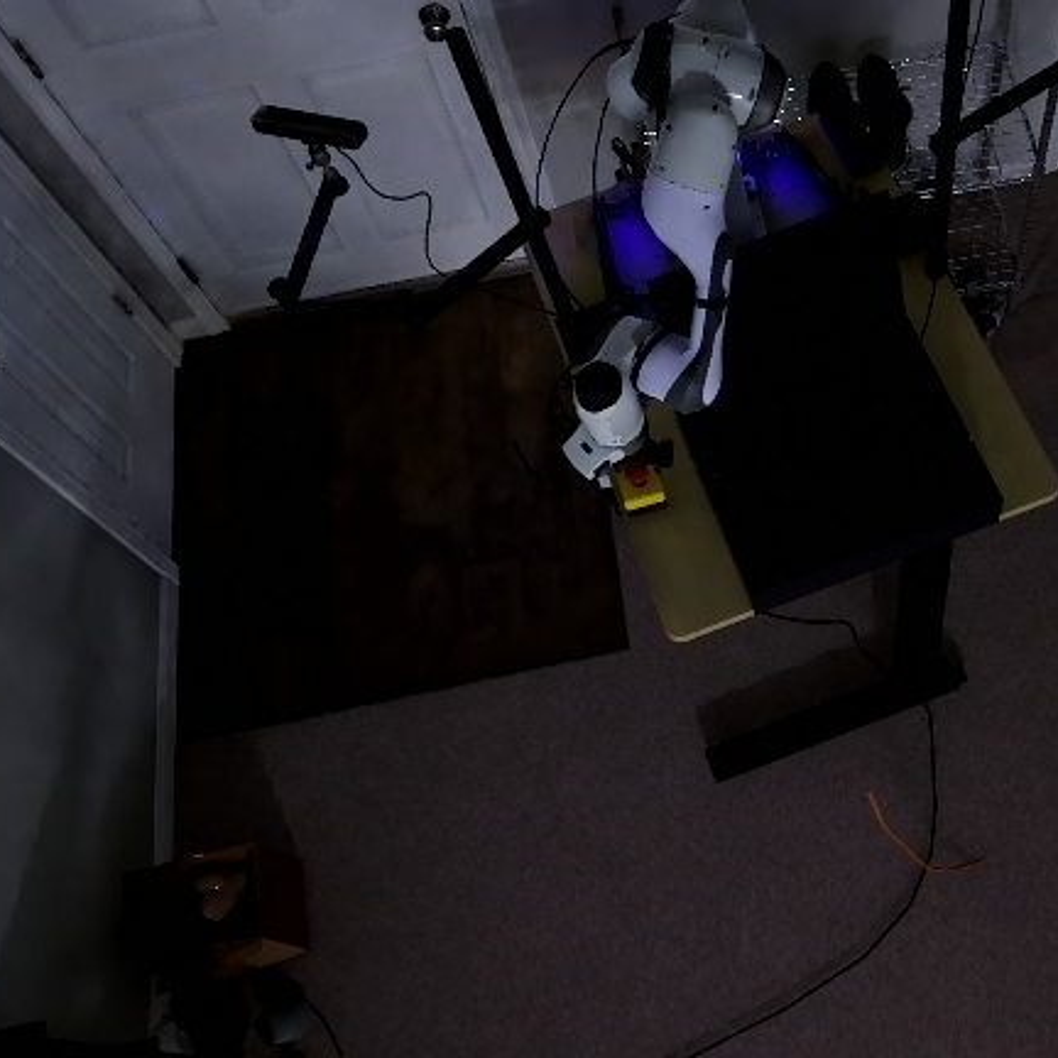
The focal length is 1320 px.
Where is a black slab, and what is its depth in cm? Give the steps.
Pixel: (806, 285)
Opposite edges: (763, 237), (861, 491)
Span in the image = √((861 - 763)² + (491 - 237)²) = 272 px
Actual span ≈ 41.9 cm
Distance = focal length × actual span / span in the image = 1320 × 41.9 / 272 = 203.3 cm
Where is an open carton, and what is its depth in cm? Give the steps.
Pixel: (231, 895)
Opposite edges: (127, 939), (305, 897)
Span in the image = √((305 - 127)² + (939 - 897)²) = 183 px
Actual span ≈ 38.5 cm
Distance = focal length × actual span / span in the image = 1320 × 38.5 / 183 = 277.7 cm
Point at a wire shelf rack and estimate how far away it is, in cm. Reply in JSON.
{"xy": [1032, 197], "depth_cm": 309.7}
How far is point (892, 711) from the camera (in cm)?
305.1
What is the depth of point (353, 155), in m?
3.27
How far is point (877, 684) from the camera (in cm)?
308.1
